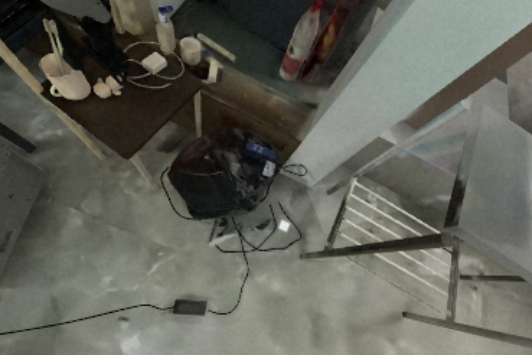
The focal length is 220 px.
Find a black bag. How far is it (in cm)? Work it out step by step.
Pixel: (199, 179)
Endpoints: (183, 157), (218, 210)
Span in pixels = sqrt((218 - 183)^2 + (210 - 157)^2) = 64 px
True span: about 25.8 cm
Distance = focal length * true span / span in pixels = 220 * 25.8 / 64 = 88.7 cm
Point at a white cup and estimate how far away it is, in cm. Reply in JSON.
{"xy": [80, 88], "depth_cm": 65.1}
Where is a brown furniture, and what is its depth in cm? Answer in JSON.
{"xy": [120, 113], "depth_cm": 69.7}
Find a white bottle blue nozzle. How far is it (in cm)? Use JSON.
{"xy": [166, 32], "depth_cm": 85.5}
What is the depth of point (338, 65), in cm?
117.0
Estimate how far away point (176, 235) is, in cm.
104.0
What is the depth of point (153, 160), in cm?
111.8
